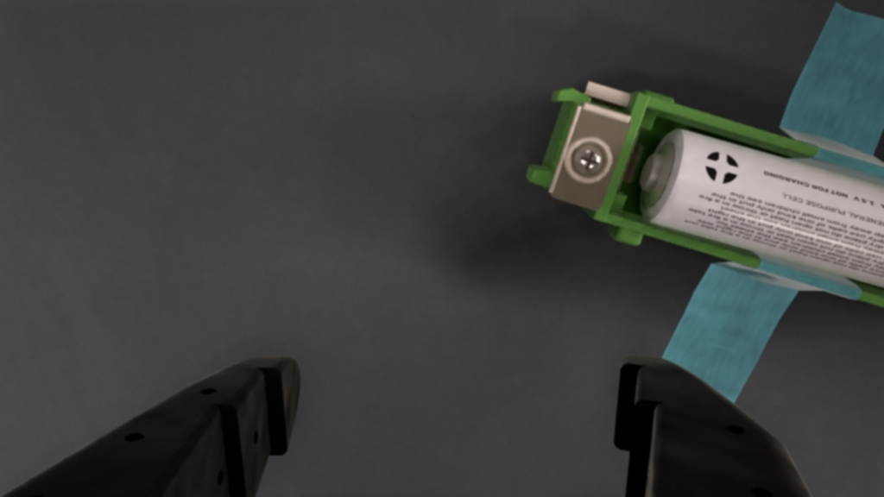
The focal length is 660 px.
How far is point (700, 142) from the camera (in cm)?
9.3
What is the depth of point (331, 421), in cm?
12.2
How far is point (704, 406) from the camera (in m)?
0.07
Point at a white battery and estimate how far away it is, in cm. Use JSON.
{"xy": [739, 210], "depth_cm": 9.2}
